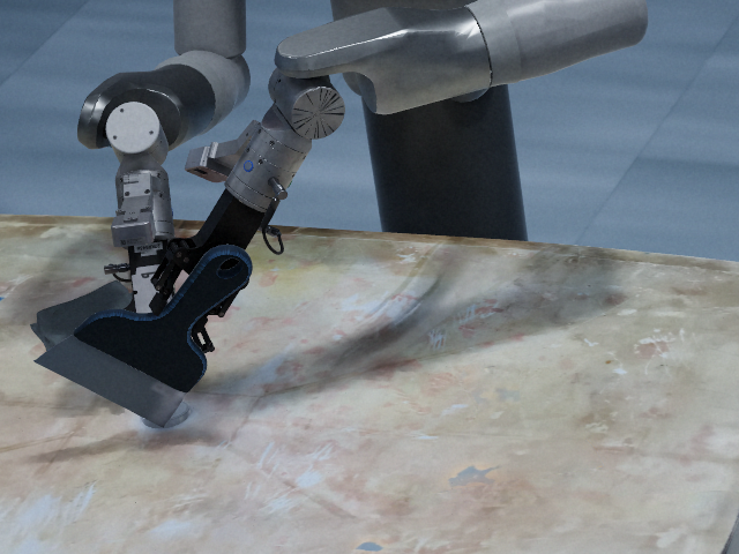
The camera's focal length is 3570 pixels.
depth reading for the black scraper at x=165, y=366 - 3.69 metres
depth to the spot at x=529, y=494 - 3.54 metres
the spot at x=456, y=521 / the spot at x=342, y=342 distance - 0.39 metres
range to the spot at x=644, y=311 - 3.81 metres
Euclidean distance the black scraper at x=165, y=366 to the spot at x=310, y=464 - 0.18 metres
